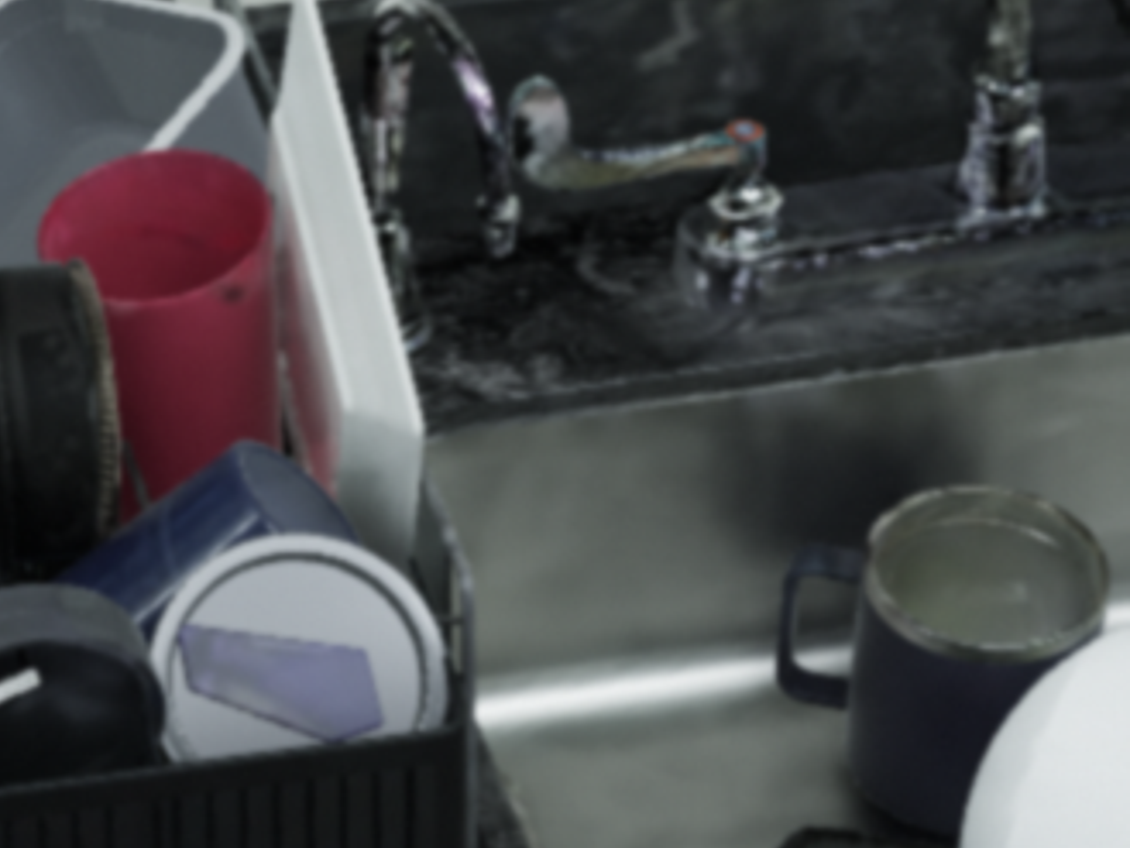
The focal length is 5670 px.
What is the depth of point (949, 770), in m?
2.086
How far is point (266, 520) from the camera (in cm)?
172.1
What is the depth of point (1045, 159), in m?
2.184
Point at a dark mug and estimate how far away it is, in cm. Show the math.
Location: (929, 705)
Edges: (845, 737), (1022, 491)
Span in pixels = sqrt((1022 - 845)^2 + (737 - 491)^2) = 303 px
Actual span: about 11.4 cm
Distance from the camera = focal length * actual span / span in pixels = 5670 * 11.4 / 303 = 213.3 cm
